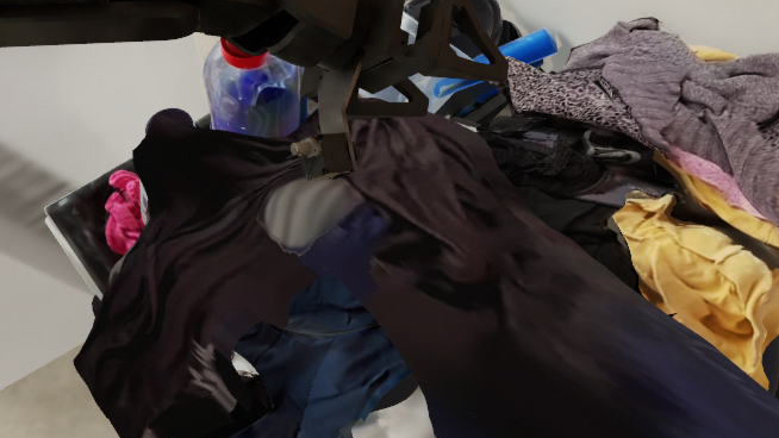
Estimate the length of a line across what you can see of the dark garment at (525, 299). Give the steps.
Actual size ≈ 15.3 cm
Opposite edges: (428, 400), (578, 245)
Size in the image = √((578 - 428)² + (400 - 245)²) = 216 px
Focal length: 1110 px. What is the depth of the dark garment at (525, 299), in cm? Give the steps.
Distance from the camera = focal length · actual size / size in the image = 1110 · 15.3 / 216 = 78.6 cm
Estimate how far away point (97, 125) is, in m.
1.503
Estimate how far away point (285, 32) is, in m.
0.682
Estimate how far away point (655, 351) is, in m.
0.779
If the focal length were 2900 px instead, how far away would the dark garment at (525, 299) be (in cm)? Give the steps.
Distance from the camera = focal length · actual size / size in the image = 2900 · 15.3 / 216 = 205.4 cm
